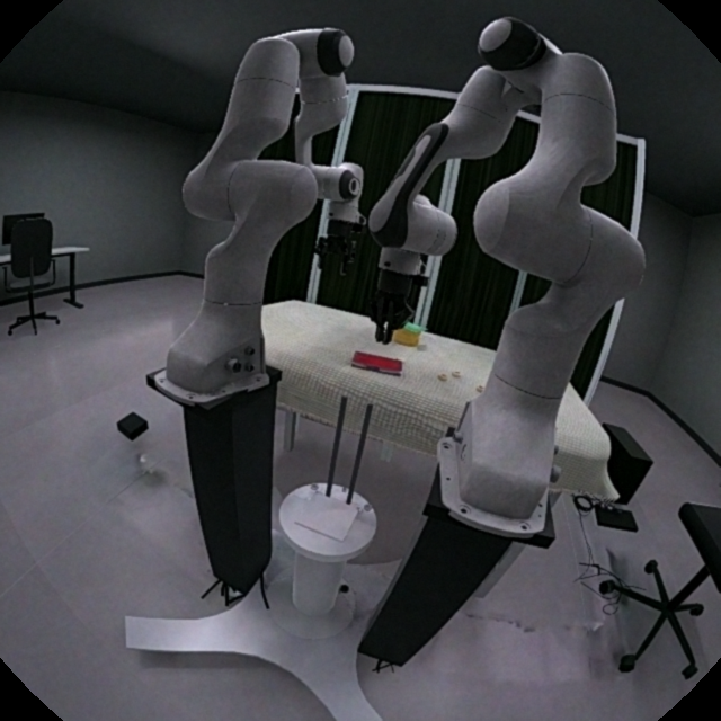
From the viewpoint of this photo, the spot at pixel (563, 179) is 26.7cm away.
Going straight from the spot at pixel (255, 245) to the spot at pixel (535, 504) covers 53.5cm.
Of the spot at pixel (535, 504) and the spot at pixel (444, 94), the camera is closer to the spot at pixel (535, 504).
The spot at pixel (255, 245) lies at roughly 46.9cm from the camera.
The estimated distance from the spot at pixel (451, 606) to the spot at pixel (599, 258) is 62.7cm.
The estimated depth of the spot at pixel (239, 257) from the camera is 46.9cm.
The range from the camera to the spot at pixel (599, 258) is 28.7cm.
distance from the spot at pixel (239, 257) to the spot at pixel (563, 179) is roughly 46.5cm
